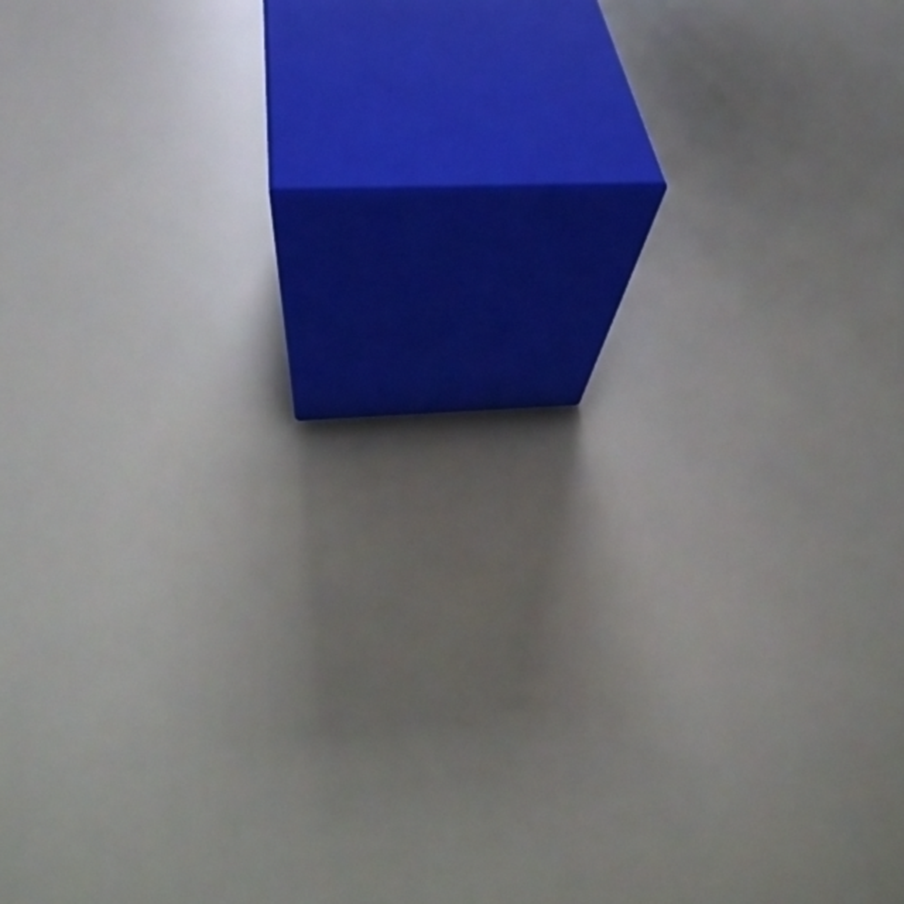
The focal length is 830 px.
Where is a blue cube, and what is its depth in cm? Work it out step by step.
Location: (471, 143)
Edges: (271, 211), (663, 196)
Size in the image = sqrt((663 - 271)**2 + (211 - 196)**2) = 392 px
True size ~ 5.9 cm
Distance = focal length * true size / size in the image = 830 * 5.9 / 392 = 12.5 cm
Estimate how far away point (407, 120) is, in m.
0.13
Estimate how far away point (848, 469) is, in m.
0.18
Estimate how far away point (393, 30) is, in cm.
14.0
